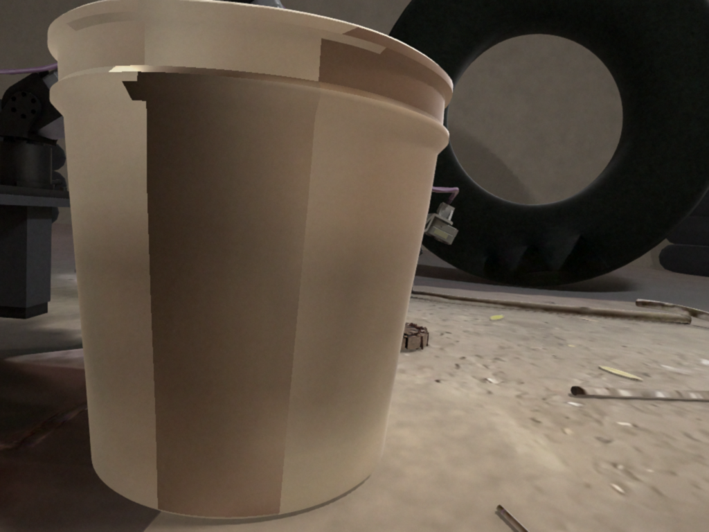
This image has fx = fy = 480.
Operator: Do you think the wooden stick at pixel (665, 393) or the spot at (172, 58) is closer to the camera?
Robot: the spot at (172, 58)
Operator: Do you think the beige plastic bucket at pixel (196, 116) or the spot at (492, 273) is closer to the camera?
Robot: the beige plastic bucket at pixel (196, 116)
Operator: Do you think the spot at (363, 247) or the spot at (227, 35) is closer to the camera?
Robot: the spot at (227, 35)
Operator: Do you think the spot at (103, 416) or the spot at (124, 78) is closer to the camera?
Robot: the spot at (124, 78)
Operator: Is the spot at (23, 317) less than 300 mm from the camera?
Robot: no
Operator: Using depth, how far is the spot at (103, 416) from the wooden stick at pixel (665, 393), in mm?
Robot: 532 mm
